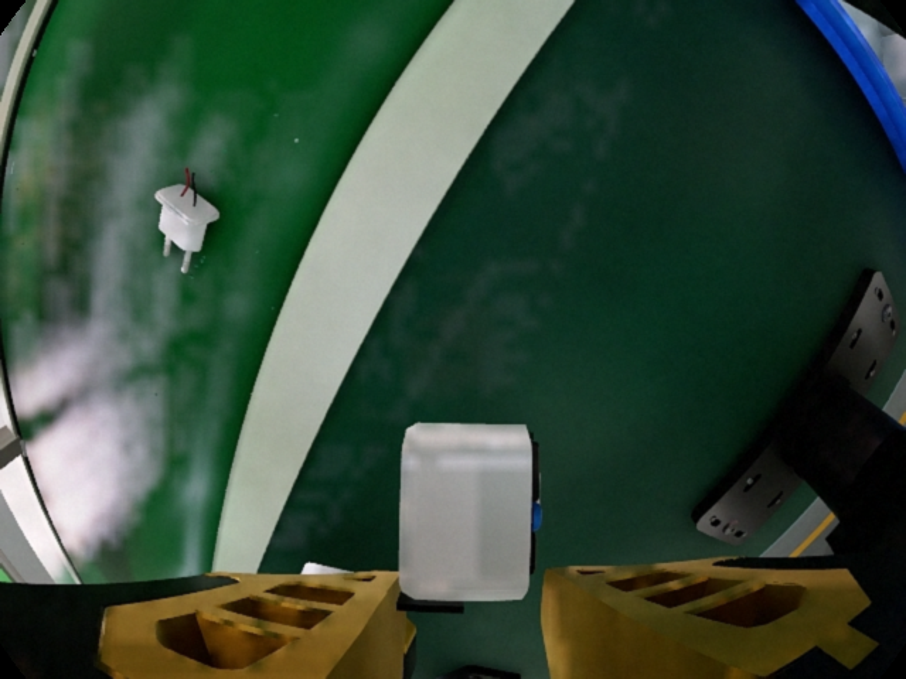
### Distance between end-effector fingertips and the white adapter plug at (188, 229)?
~18.4cm

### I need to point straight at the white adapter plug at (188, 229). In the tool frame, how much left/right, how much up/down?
left 13.0cm, then up 10.7cm

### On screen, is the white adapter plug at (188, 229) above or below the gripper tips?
above

